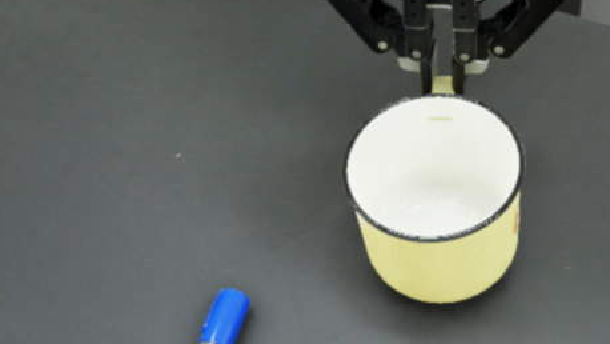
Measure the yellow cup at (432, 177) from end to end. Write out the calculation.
Physical span ~ 11.3 cm
Edge pixels: (391, 104), (492, 283)
Apparent span = sqrt((492 - 391)**2 + (283 - 104)**2) = 206 px
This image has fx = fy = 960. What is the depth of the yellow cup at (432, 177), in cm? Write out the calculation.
Distance = focal length * physical span / apparent span = 960 * 11.3 / 206 = 52.7 cm
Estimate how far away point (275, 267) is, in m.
0.589
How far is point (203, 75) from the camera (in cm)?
68.8
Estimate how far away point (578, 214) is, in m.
0.576
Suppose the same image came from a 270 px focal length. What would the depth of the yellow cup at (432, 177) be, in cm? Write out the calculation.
Distance = focal length * physical span / apparent span = 270 * 11.3 / 206 = 14.8 cm
